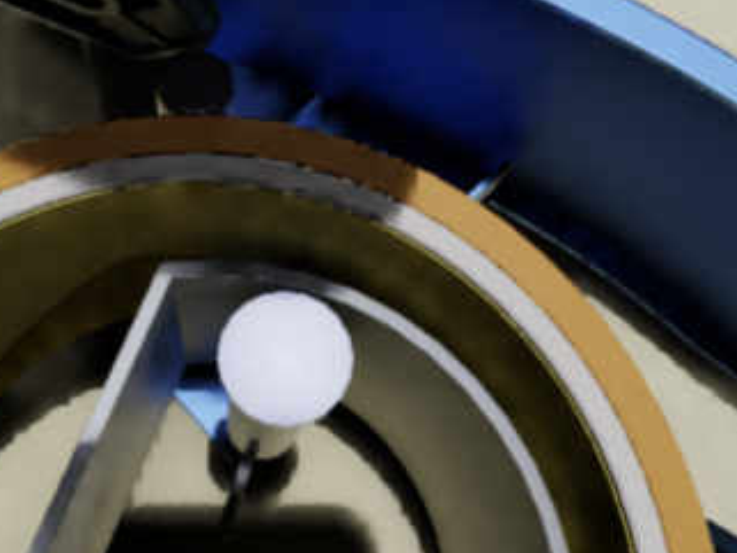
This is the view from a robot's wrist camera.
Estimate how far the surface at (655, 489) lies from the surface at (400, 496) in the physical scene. 0.065 m
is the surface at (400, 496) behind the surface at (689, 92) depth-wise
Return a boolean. true
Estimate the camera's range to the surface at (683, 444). 0.152 m
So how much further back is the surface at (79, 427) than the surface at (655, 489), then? 0.055 m
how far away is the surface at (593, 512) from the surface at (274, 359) 0.033 m
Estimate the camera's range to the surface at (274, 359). 0.090 m
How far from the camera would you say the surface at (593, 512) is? 0.088 m
